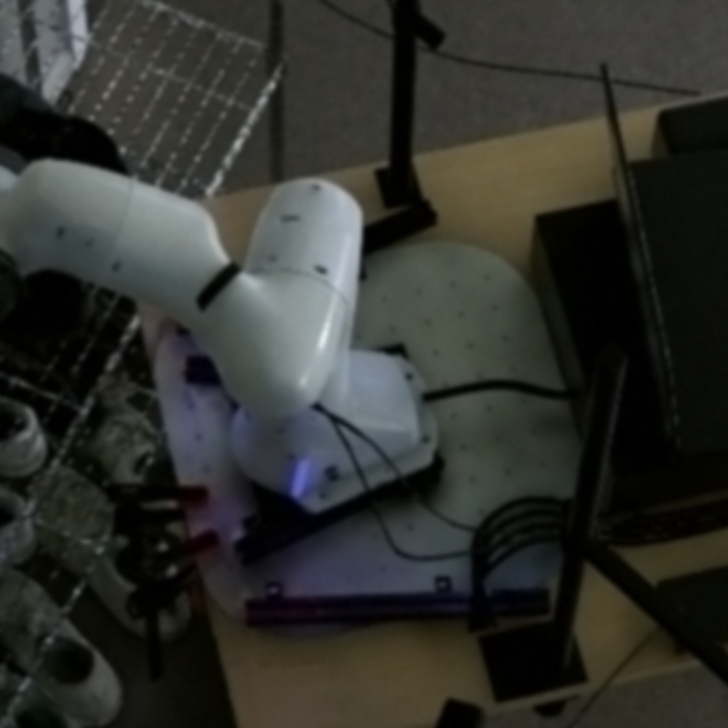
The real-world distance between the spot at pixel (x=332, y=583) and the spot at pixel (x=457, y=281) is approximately 0.40 m.
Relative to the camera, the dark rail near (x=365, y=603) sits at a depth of 3.32 m.
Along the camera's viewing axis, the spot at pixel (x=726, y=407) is 3.31 m out.
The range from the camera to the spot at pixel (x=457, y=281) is 3.52 m.
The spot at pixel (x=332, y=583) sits 3.35 m from the camera.
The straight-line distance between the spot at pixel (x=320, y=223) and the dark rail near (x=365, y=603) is 0.47 m.
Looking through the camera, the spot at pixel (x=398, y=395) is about 3.33 m away.
